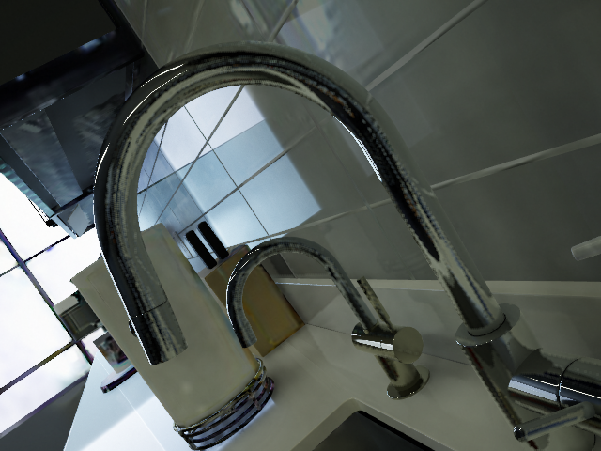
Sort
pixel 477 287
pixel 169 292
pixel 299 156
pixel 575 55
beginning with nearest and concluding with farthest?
pixel 575 55, pixel 477 287, pixel 299 156, pixel 169 292

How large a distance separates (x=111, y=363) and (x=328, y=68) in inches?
61.11

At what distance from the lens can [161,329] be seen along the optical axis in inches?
12.95

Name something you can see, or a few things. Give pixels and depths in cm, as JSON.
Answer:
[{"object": "knives", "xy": [191, 235], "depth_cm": 96.9}, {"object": "small chrome faucet", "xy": [388, 342], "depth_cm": 50.9}, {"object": "large chrome faucet", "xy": [455, 275], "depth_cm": 33.9}]

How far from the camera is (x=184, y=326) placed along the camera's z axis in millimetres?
711

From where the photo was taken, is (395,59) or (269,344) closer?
(395,59)

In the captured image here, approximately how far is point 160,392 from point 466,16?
649 mm

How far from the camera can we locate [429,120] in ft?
1.26

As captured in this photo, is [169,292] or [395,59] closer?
[395,59]

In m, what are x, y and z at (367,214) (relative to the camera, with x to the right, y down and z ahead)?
(0.077, -0.012, 0.554)

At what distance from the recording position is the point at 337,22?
0.41m

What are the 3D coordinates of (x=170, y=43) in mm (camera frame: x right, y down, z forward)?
(-202, -282, 754)

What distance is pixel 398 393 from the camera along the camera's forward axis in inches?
21.87

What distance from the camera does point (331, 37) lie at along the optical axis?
1.392 feet

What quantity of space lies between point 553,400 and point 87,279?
1.989 ft

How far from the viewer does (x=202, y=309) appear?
29.04 inches

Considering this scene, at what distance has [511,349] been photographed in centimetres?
33.4

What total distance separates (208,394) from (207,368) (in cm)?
3.7
